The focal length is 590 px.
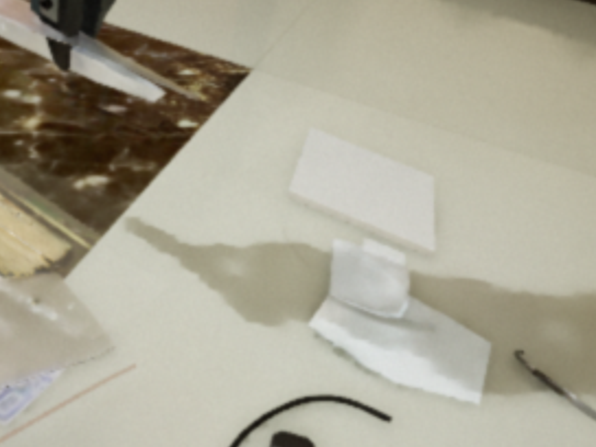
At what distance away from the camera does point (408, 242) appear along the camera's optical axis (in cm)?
49.8

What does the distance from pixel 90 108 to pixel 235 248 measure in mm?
234

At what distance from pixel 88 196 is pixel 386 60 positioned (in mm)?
584

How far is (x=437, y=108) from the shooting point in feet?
2.599

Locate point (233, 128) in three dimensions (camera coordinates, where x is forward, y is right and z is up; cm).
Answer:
(60.2, -6.9, 9.4)

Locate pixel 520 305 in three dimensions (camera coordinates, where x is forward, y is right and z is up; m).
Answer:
(0.476, 0.170, -0.067)

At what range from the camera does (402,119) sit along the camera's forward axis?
0.733 m

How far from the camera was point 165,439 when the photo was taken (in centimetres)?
28.9

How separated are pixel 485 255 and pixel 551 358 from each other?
0.384ft

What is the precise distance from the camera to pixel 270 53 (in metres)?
0.809

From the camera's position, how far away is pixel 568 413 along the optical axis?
1.277 feet

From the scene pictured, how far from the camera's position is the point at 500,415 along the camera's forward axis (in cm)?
37.1

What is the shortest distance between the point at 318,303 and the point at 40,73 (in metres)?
0.393

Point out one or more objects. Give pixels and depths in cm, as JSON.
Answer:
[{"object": "pale pinkish paper", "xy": [86, 55], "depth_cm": 29.0}, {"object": "white tissue", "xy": [358, 314], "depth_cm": 40.1}]

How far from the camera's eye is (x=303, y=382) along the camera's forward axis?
1.141 feet
